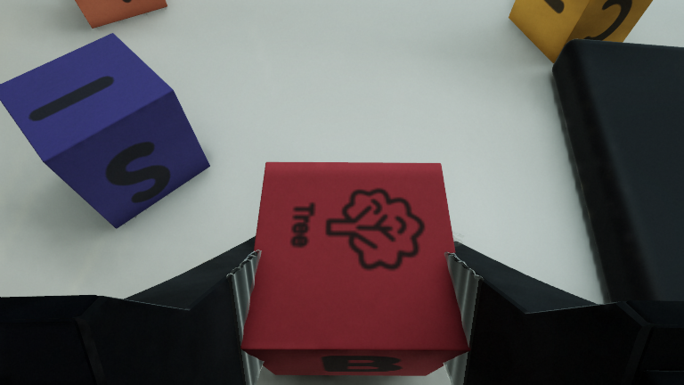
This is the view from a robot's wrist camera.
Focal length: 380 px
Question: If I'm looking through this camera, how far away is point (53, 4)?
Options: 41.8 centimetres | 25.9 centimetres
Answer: 25.9 centimetres

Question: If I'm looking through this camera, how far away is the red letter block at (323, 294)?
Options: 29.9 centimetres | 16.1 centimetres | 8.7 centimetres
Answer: 8.7 centimetres

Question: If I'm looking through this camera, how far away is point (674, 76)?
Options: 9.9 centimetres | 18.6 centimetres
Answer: 18.6 centimetres

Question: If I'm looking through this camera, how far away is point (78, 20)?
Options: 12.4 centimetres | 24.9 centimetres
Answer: 24.9 centimetres

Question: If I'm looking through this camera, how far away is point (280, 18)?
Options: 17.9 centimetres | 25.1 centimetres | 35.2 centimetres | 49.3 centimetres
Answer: 25.1 centimetres

